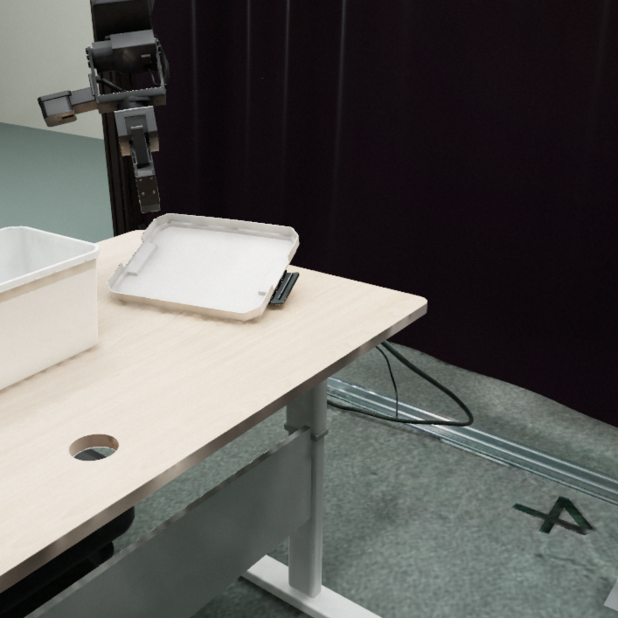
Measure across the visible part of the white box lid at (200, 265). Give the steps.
Actual size ≈ 25.8 cm
Opposite edges: (132, 256), (298, 278)
Size in pixels = sqrt((298 - 132)^2 + (278 - 256)^2) = 167 px
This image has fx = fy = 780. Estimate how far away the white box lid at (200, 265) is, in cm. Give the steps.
Depth = focal length * actual size / size in pixels = 780 * 25.8 / 167 = 120.5 cm
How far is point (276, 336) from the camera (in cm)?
100.3
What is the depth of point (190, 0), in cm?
264.7
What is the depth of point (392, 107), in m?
2.245
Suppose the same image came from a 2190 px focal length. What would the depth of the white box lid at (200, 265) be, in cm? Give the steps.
Depth = focal length * actual size / size in pixels = 2190 * 25.8 / 167 = 338.3 cm
